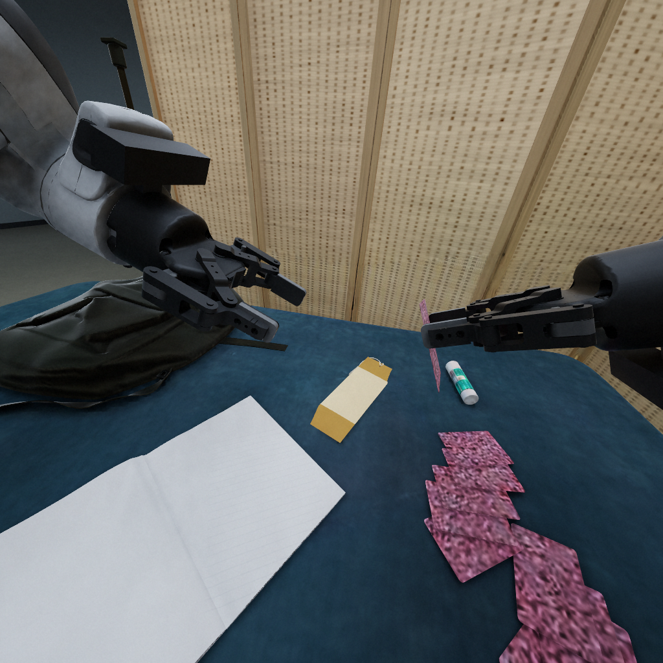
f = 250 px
Determine the additional camera distance of the playing card at pixel [467, 447] over the spot at [592, 257]. (in centimetres) Round it. Say it as you would aloud.
Eighteen centimetres

The black backpack at pixel [83, 350] to the playing card at pixel [467, 447], how far? (in centimetres) Round it. Say it as you would aloud.
Sixty-two centimetres

Depth of the black backpack at pixel [83, 350] from the viewer? (in centimetres) Round it. Say it as you would aloud.
Forty centimetres

